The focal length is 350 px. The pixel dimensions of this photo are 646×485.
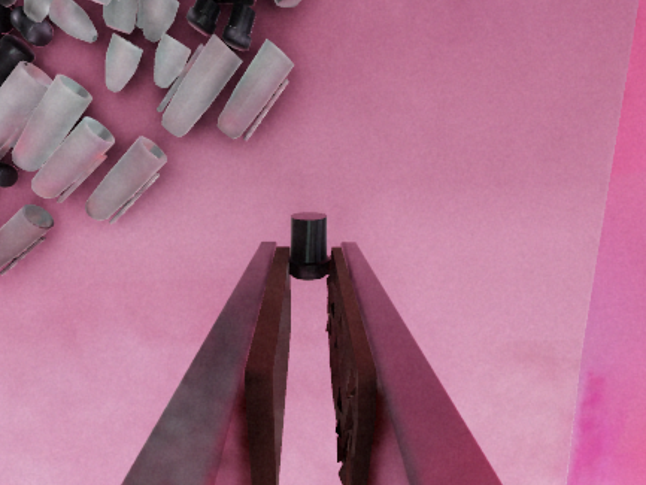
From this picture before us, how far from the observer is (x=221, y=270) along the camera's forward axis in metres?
0.133

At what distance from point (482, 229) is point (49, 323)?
0.177m

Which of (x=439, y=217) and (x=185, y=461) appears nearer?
(x=185, y=461)

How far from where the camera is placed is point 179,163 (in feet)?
0.400

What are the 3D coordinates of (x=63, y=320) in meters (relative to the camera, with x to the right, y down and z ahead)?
(-0.110, 0.033, 0.136)

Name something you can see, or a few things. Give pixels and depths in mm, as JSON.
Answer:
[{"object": "loose pen plug", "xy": [240, 27], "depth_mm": 105}]

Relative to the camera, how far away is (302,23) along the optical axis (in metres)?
0.113

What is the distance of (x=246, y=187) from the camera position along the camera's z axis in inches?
4.93

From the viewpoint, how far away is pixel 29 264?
0.129m

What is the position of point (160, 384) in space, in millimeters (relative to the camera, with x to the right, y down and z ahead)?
(-73, 63, 145)

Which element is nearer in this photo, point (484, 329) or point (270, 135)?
point (270, 135)

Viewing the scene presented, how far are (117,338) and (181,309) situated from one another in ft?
0.105

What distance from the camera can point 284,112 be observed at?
11.9 centimetres

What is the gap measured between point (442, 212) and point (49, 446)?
20.7 cm

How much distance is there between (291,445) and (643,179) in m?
0.175

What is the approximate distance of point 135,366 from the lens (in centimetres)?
14.3

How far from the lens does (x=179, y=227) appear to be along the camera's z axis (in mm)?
128

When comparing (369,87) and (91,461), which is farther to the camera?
(91,461)
